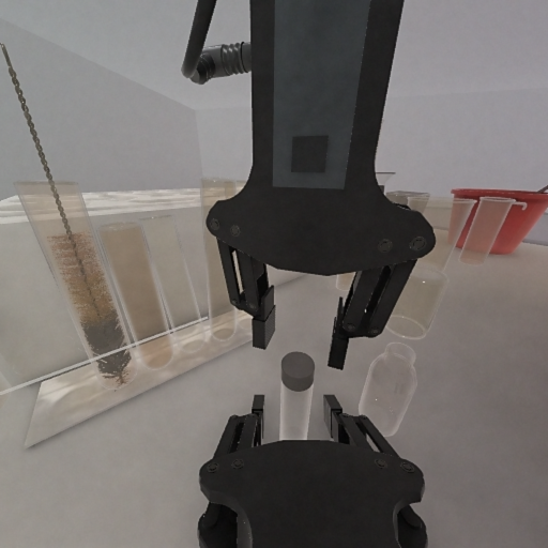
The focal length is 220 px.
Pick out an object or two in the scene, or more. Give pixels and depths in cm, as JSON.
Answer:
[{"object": "clear vial", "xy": [297, 417], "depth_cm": 13.7}, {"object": "clear plastic cup", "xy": [481, 227], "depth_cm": 45.3}, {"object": "clear glass container", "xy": [396, 379], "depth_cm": 14.8}, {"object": "glass test tube", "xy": [133, 246], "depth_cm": 16.5}]

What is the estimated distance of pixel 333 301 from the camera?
1.145 ft

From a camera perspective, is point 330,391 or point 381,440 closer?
point 381,440

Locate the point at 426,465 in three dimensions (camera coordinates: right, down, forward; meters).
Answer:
(0.108, 0.136, 0.153)

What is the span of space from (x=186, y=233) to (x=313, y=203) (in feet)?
0.717

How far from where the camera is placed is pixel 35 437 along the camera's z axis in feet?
0.544

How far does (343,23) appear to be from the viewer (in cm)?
5.9

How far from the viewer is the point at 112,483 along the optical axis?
5.65 inches

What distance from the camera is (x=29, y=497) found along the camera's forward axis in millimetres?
137

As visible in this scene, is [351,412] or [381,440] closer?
[381,440]

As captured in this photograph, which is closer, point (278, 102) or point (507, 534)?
point (278, 102)

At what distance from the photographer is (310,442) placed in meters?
0.104

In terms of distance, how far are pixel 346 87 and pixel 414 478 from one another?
5.52 inches

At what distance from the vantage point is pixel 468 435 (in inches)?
6.72

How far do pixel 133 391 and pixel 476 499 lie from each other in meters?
0.270

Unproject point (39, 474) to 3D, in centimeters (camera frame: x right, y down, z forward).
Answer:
(-16.1, 13.7, 14.7)

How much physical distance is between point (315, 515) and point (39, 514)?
0.591ft

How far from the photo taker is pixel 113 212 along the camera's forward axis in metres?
0.211
